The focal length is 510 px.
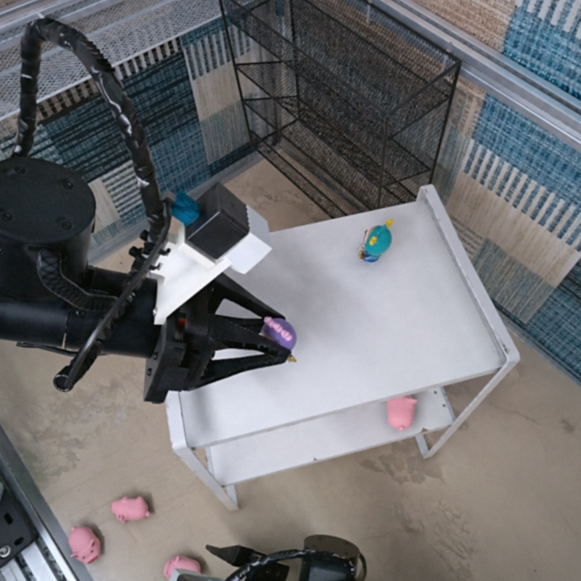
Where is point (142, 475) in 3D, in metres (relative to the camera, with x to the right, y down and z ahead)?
(-0.211, 0.265, 0.725)

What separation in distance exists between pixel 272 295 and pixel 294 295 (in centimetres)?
2.1

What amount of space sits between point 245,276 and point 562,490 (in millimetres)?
555

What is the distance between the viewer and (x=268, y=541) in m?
0.673

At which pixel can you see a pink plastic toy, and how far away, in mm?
[125,507], 675 mm

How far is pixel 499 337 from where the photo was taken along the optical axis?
0.425m

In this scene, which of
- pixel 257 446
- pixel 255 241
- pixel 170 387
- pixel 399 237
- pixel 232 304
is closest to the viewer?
pixel 255 241

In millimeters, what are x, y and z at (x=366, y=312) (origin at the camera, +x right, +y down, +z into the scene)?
(71, 21, 470)

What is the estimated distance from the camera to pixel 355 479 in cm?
71.0

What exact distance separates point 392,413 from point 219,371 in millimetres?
267

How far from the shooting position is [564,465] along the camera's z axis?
0.709 meters

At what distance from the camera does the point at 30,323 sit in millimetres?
316

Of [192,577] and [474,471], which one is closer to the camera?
[192,577]

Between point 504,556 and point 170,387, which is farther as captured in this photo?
point 504,556

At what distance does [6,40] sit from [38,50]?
0.433 m

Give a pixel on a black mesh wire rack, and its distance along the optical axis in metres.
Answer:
[400,106], 0.561 metres

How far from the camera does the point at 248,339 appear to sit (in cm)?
35.8

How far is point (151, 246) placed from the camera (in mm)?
307

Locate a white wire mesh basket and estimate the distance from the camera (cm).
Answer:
(130, 56), 67.3 cm

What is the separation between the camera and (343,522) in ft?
2.235
